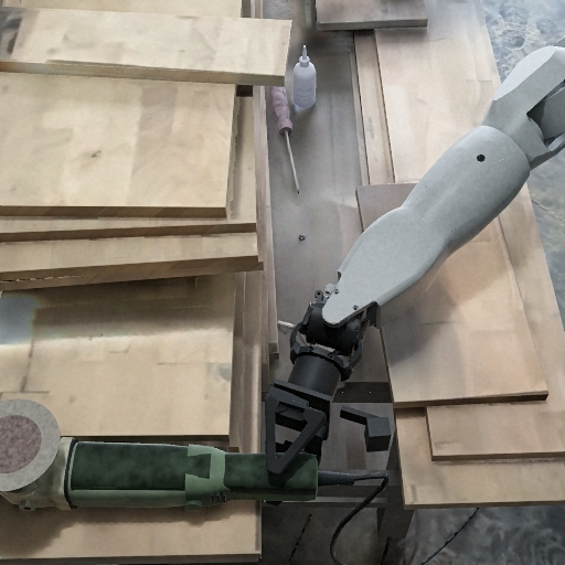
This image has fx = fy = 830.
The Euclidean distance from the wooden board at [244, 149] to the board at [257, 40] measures 15.4 cm.
